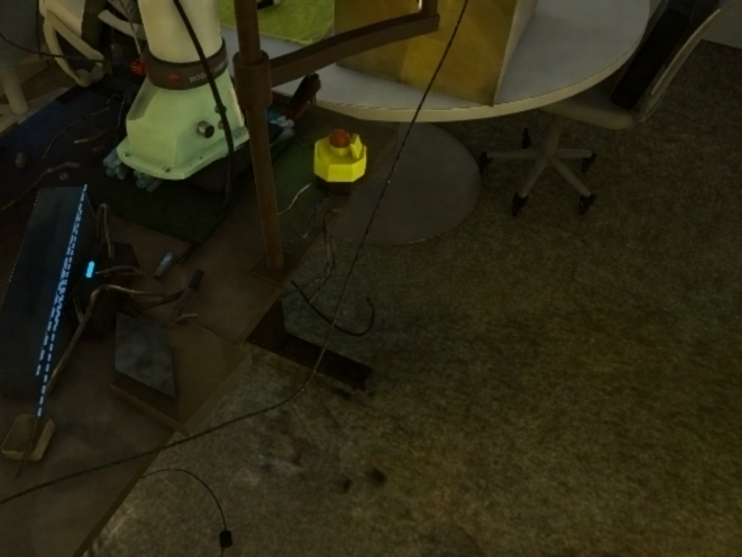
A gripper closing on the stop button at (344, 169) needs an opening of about 84 millimetres.
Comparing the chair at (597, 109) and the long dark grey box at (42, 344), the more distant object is the chair.
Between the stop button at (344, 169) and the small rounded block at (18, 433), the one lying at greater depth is the stop button.
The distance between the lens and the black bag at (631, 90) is 1750 millimetres.
